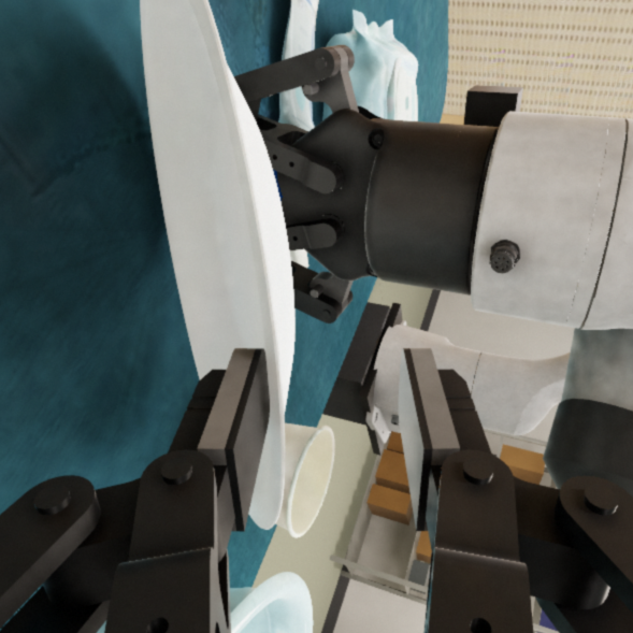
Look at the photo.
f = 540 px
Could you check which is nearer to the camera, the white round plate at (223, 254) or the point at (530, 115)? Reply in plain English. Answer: The nearer one is the point at (530, 115).
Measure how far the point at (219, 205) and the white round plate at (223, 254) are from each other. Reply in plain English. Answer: ~1.0 inches
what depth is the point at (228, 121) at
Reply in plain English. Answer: It's roughly 4.7 inches from the lens.
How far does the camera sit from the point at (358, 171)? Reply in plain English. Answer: Estimated at 9.8 inches.
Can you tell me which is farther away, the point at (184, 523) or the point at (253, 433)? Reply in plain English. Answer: The point at (253, 433), I'd say.
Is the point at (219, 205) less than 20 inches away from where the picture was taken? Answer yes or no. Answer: yes
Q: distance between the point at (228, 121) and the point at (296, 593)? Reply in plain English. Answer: Somewhere around 12.0 inches.
